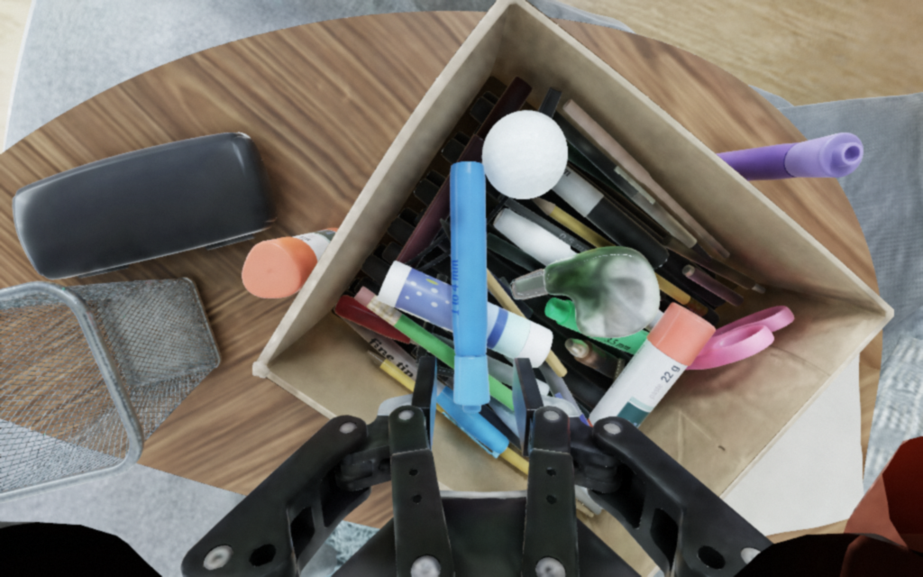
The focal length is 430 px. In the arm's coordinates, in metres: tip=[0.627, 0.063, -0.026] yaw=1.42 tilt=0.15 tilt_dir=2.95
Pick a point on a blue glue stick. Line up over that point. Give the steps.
Blue glue stick: at (427, 300)
Where the gripper would land: (473, 363)
Gap right in the picture ≈ -0.023 m
Gap up in the picture ≈ 0.026 m
Picture right, in the arm's axes = (cos(yaw), sin(yaw)) = (cos(1.42), sin(1.42)) = (0.150, 0.989)
Picture up, in the arm's axes = (-sin(yaw), cos(yaw)) = (-0.989, 0.150)
Move = gap right × picture right + gap up × picture up = -0.023 × (0.150, 0.989) + 0.026 × (-0.989, 0.150) = (-0.029, -0.019) m
New position = tip + move = (0.627, 0.063) + (-0.029, -0.019) = (0.598, 0.044) m
Length of the move = √((-0.029)² + (-0.019)²) = 0.035 m
Lined up before the move (within 0.02 m)? 0.035 ≥ 0.02, so no
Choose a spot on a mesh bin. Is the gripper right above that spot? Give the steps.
Mesh bin: at (132, 325)
Where the gripper would land: (473, 363)
Gap right in the picture ≈ -0.239 m
Gap up in the picture ≈ -0.012 m (as if seen from straight overhead; perspective puts the point's pixel above the landing spot)
Picture right, in the arm's axes = (cos(yaw), sin(yaw)) = (cos(1.42), sin(1.42)) = (0.150, 0.989)
Picture up, in the arm's axes = (-sin(yaw), cos(yaw)) = (-0.989, 0.150)
Move = gap right × picture right + gap up × picture up = -0.239 × (0.150, 0.989) + (-0.012) × (-0.989, 0.150) = (-0.024, -0.238) m
New position = tip + move = (0.627, 0.063) + (-0.024, -0.238) = (0.603, -0.175) m
Length of the move = √((-0.024)² + (-0.238)²) = 0.239 m
Lined up (within 0.02 m)? 0.239 ≥ 0.02, so no
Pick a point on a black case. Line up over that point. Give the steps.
Black case: at (196, 183)
Where the gripper would land: (473, 363)
Gap right in the picture ≈ -0.162 m
Gap up in the picture ≈ 0.085 m
Picture right, in the arm's axes = (cos(yaw), sin(yaw)) = (cos(1.42), sin(1.42)) = (0.150, 0.989)
Picture up, in the arm's axes = (-sin(yaw), cos(yaw)) = (-0.989, 0.150)
Move = gap right × picture right + gap up × picture up = -0.162 × (0.150, 0.989) + 0.085 × (-0.989, 0.150) = (-0.108, -0.147) m
New position = tip + move = (0.627, 0.063) + (-0.108, -0.147) = (0.519, -0.084) m
Length of the move = √((-0.108)² + (-0.147)²) = 0.182 m
Lined up before the move (within 0.02 m)? 0.182 ≥ 0.02, so no
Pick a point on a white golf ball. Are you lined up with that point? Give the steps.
White golf ball: at (523, 158)
Where the gripper would land: (473, 363)
Gap right in the picture ≈ 0.022 m
Gap up in the picture ≈ 0.094 m
Picture right, in the arm's axes = (cos(yaw), sin(yaw)) = (cos(1.42), sin(1.42)) = (0.150, 0.989)
Picture up, in the arm's axes = (-sin(yaw), cos(yaw)) = (-0.989, 0.150)
Move = gap right × picture right + gap up × picture up = 0.022 × (0.150, 0.989) + 0.094 × (-0.989, 0.150) = (-0.090, 0.036) m
New position = tip + move = (0.627, 0.063) + (-0.090, 0.036) = (0.537, 0.099) m
Length of the move = √((-0.090)² + 0.036²) = 0.097 m
Lined up (within 0.02 m)? 0.097 ≥ 0.02, so no
